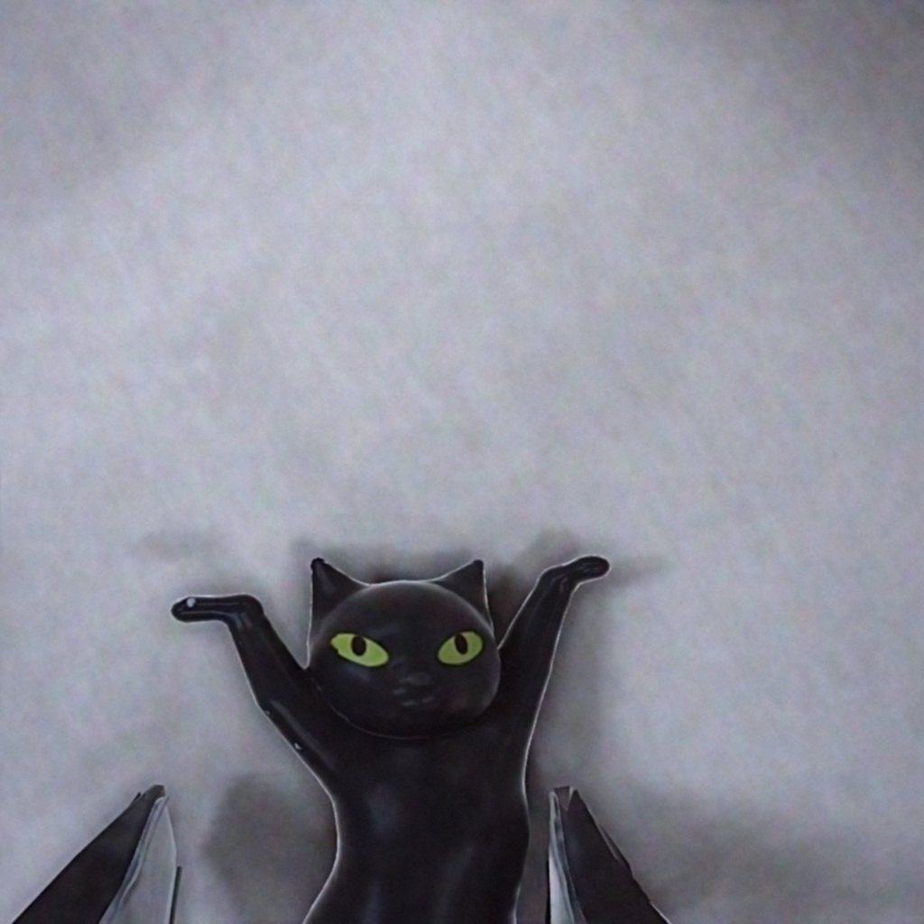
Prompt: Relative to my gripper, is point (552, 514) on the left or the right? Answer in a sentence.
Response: In the photo, point (552, 514) is found to the right of the gripper.

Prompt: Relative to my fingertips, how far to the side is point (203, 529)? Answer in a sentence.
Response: Laterally, point (203, 529) lies away from the gripper tips by 0.7 inches left.

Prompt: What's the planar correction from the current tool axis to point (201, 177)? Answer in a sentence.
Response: In the tool frame, pointing the fingers straight at point (201, 177) calls for a shift of 0.7 inches left and 2.3 inches up.

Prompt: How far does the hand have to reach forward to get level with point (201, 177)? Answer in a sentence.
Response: To be level with point (201, 177), the gripper must still advance 1.4 inches.

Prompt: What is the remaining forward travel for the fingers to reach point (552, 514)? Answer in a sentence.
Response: Along the tool axis, point (552, 514) sits beyond the tool tip by 0.7 inches.

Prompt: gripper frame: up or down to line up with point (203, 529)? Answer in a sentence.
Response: For pointing at point (203, 529), the required vertical shift in the gripper's frame is up.

